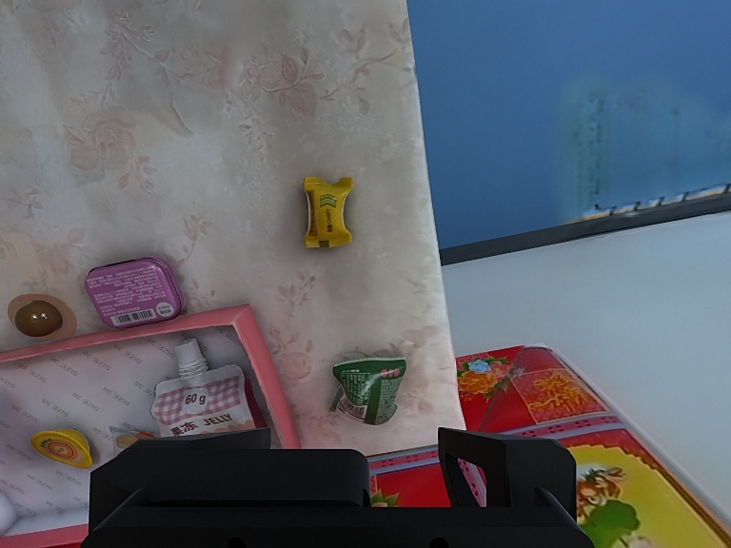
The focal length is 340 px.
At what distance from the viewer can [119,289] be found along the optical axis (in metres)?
0.235

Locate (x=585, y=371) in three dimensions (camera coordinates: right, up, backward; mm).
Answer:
(238, -105, -363)

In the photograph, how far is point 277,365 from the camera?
0.904ft

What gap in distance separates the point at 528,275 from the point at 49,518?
709 millimetres

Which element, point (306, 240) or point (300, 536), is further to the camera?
point (306, 240)

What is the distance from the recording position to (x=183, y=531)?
0.066 metres

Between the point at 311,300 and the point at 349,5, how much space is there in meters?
0.188

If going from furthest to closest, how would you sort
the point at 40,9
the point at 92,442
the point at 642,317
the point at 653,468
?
the point at 642,317
the point at 92,442
the point at 653,468
the point at 40,9

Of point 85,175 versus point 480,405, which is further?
point 480,405

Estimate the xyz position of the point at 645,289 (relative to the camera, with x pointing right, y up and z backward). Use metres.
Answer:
(0.413, -0.023, -0.495)

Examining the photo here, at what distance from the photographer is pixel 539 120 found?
755mm

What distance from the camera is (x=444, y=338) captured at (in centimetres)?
27.0

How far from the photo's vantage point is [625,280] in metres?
0.534

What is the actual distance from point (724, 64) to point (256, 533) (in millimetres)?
1153

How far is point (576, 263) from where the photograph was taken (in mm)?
633

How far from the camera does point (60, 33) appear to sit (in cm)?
19.8

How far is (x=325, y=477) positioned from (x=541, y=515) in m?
0.048
